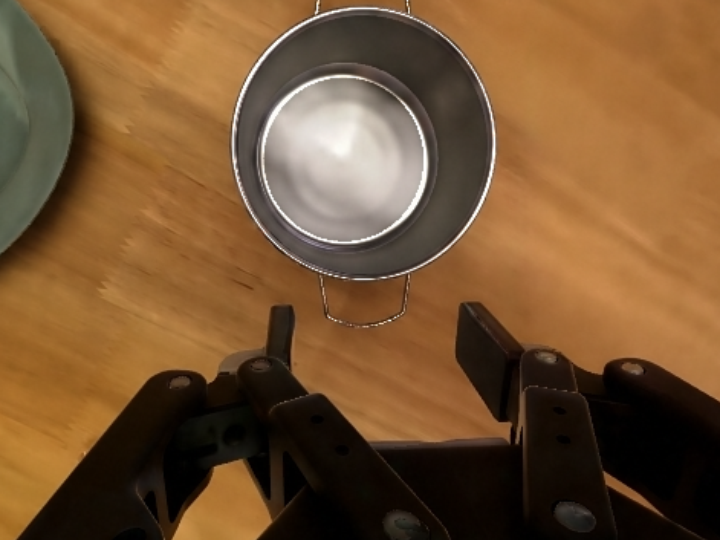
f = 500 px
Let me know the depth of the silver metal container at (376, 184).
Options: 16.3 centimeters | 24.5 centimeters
24.5 centimeters
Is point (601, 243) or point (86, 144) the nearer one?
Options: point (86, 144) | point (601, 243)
point (86, 144)
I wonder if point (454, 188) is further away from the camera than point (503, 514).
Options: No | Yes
Yes
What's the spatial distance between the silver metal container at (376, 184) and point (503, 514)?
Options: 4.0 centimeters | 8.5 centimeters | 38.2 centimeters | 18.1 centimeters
18.1 centimeters
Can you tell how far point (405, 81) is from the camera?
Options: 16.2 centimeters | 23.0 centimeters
23.0 centimeters
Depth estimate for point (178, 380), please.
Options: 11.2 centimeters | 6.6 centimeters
11.2 centimeters
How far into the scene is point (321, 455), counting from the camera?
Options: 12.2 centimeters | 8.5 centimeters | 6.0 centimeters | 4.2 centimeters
8.5 centimeters
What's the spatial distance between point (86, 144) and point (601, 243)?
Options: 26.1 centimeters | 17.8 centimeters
26.1 centimeters
